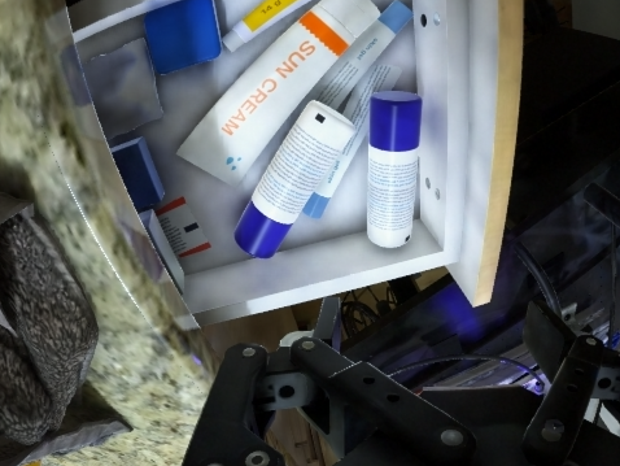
1. Please report the distance between the lens and the white bottle located at (x=388, y=229). Report lengths in mm.
Around 271 millimetres
2. What's the distance to the white cylindrical container located at (x=313, y=146) from the camera position (mm)?
Around 226 millimetres
3. Estimate the real-world distance between the spot at pixel (x=71, y=388) and the white bottle located at (x=388, y=229). Report lengths in mm.
Around 243 millimetres
4. How far into the scene is the spot at pixel (x=71, y=388), counting from the camera (mm)?
Around 162 millimetres
5. The spot at pixel (x=280, y=69) and the spot at pixel (x=213, y=170): which one is nearer to the camera?
The spot at pixel (x=280, y=69)
6. Tell me the distance between the camera and the spot at pixel (x=215, y=286). Report lengths in mm.
Around 291 millimetres
7. I want to know how far the spot at pixel (x=53, y=184) is from the camera. Report lengths in mm.
Around 127 millimetres
